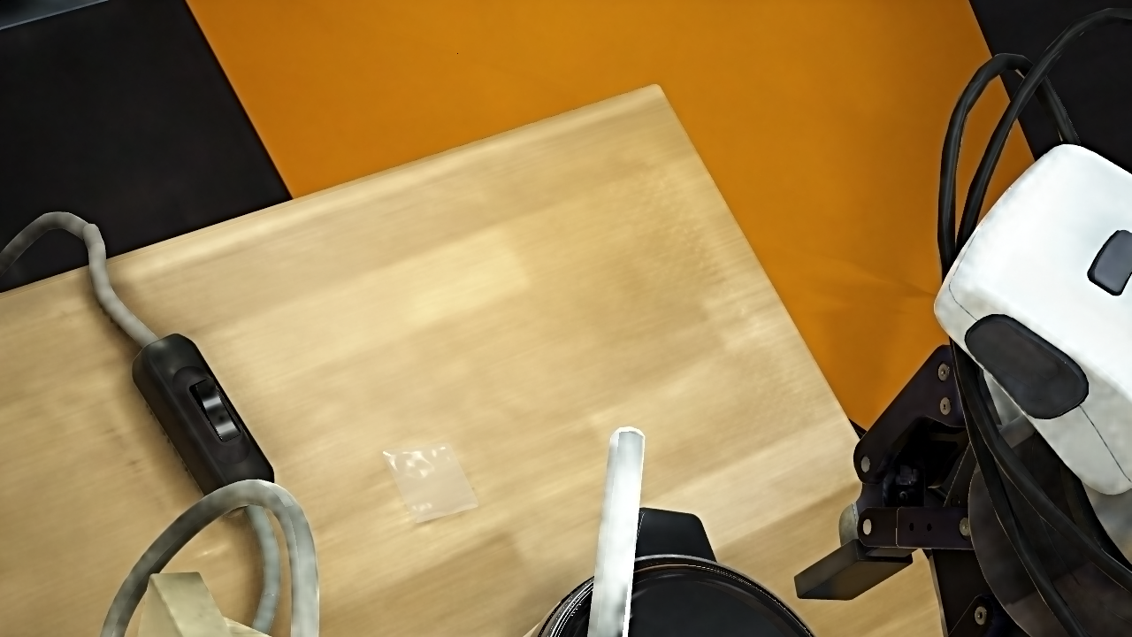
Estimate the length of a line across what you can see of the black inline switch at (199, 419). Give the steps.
Physical size ≈ 2.4 cm
Endpoints: (169, 438), (230, 401)
Apparent size = √((230 - 169)² + (438 - 401)²) = 71 px
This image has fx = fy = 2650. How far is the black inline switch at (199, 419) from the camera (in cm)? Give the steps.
Depth = focal length · physical size / apparent size = 2650 · 2.4 / 71 = 89.6 cm
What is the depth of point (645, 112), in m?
1.06
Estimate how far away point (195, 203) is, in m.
1.83
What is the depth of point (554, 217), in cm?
101.3
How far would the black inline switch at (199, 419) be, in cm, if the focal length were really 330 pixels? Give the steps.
Depth = focal length · physical size / apparent size = 330 · 2.4 / 71 = 11.2 cm
